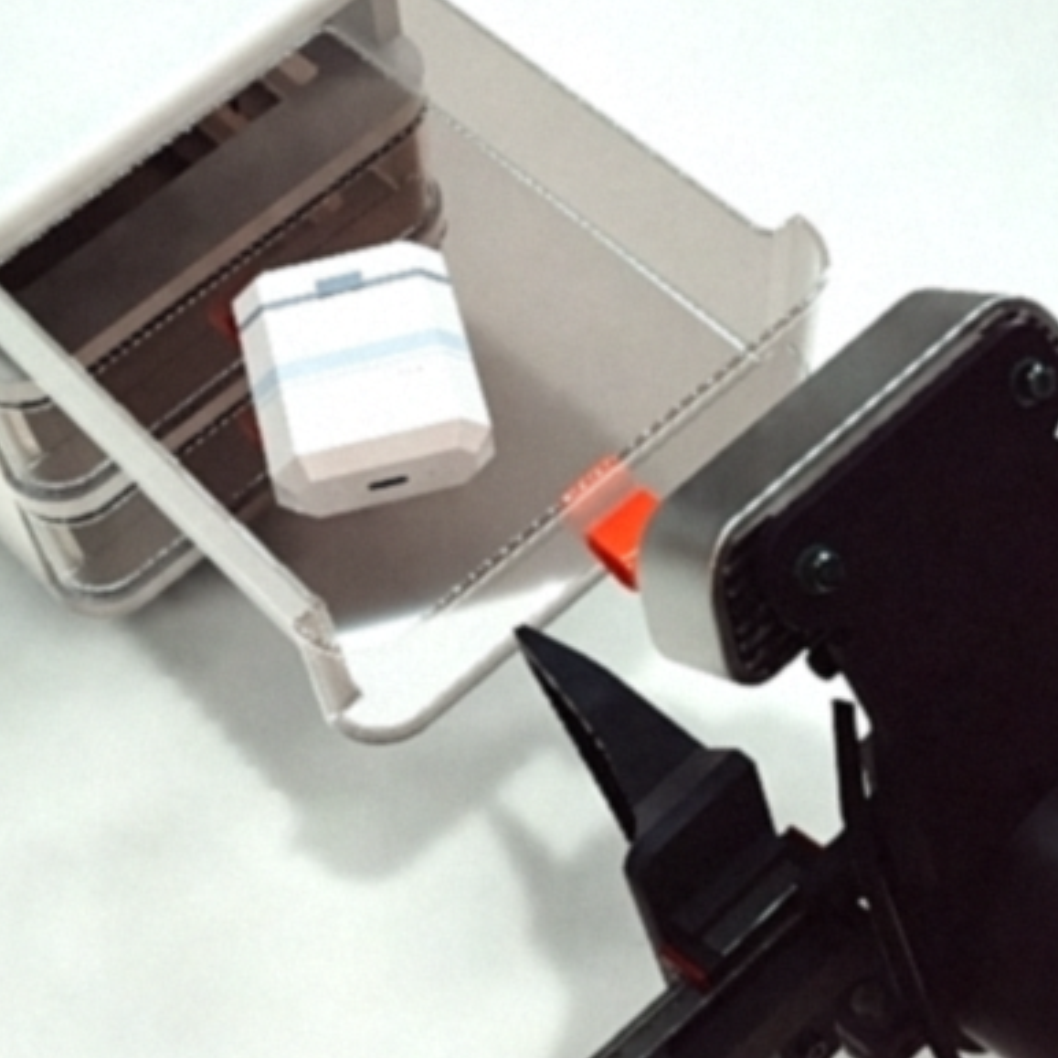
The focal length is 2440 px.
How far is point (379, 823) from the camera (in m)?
0.580
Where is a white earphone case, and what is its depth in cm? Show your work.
Location: (330, 426)
Edges: (335, 258), (392, 501)
Span in pixels = sqrt((392 - 335)^2 + (501 - 258)^2) = 250 px
Actual span ≈ 5.4 cm
Distance from the camera = focal length * actual span / span in pixels = 2440 * 5.4 / 250 = 52.7 cm
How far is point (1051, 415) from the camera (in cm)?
36.0
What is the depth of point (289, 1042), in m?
0.553
